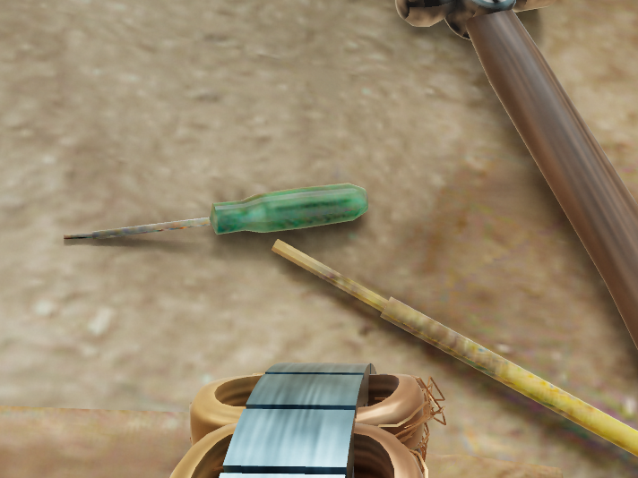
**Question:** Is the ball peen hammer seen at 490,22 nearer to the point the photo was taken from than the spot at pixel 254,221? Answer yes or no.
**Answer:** no

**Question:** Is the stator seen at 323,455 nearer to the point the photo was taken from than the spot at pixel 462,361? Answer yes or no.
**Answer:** yes

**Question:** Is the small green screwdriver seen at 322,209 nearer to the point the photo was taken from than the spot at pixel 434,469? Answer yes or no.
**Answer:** no

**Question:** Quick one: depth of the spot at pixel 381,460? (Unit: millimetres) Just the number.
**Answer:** 148

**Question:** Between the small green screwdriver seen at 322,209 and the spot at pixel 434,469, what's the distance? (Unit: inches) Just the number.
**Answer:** 6.5

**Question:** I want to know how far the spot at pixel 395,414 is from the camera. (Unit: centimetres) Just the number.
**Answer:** 15.6

